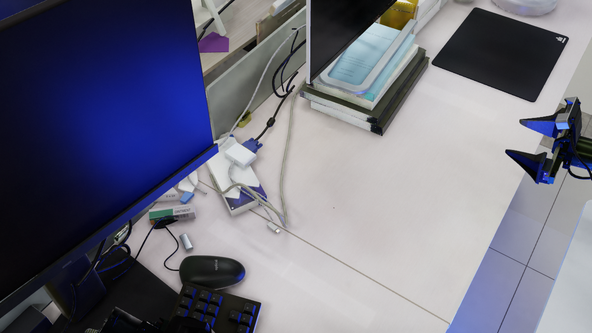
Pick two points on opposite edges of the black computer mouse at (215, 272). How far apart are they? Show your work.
Physical span ≈ 11.5 cm
Edge pixels: (179, 267), (244, 276)
Span in pixels = √((244 − 179)² + (276 − 267)²) = 66 px
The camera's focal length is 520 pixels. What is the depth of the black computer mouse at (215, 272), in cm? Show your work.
Depth = focal length × physical span ÷ span in pixels = 520 × 11.5 ÷ 66 = 90.6 cm
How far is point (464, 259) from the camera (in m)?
0.960
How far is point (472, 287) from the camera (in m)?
1.751
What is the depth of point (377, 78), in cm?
115.1
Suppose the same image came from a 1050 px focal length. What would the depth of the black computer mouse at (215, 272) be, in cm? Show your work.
Depth = focal length × physical span ÷ span in pixels = 1050 × 11.5 ÷ 66 = 183.0 cm
